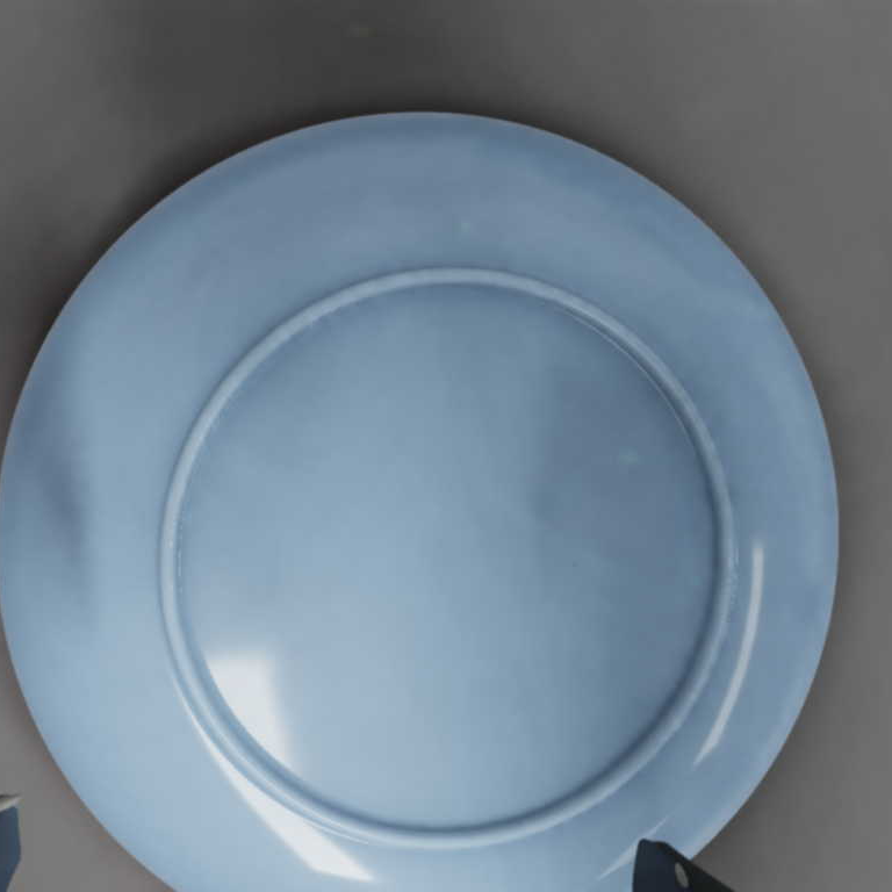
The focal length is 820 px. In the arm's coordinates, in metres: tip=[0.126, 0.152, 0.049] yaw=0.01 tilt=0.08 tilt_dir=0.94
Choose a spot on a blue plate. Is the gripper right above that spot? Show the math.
Blue plate: at (537, 526)
Going straight down, the gripper lands at: (323, 717)
Offset right in the image ≈ 0.041 m
Offset up in the image ≈ 0.041 m
Image right, in the arm's axes = (cos(yaw), sin(yaw)) = (cos(0.01), sin(0.01)) = (1.000, 0.010)
Image up, in the arm's axes = (-sin(yaw), cos(yaw)) = (-0.010, 1.000)
Move = offset right × image right + offset up × image up = 0.041 × (1.000, 0.010) + 0.041 × (-0.010, 1.000) = (0.041, 0.041) m
Target = tip + move = (0.126, 0.152) + (0.041, 0.041) = (0.167, 0.193) m
Distance to move = √(0.041² + 0.041²) = 0.058 m
Lined up (within 0.02 m)? 0.058 ≥ 0.02, so no
